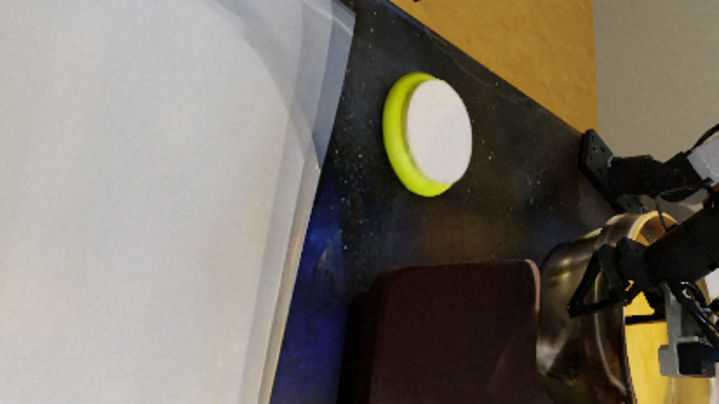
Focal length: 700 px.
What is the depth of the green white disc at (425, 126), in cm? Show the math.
Real size ≈ 13.4 cm
Edges: (425, 73), (425, 196)
Size in pixels = 196 - 73 = 123 px
Depth = focal length · real size / size in pixels = 700 · 13.4 / 123 = 76.3 cm
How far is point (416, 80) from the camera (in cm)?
75.5
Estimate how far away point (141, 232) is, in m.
0.47
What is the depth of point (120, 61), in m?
0.48
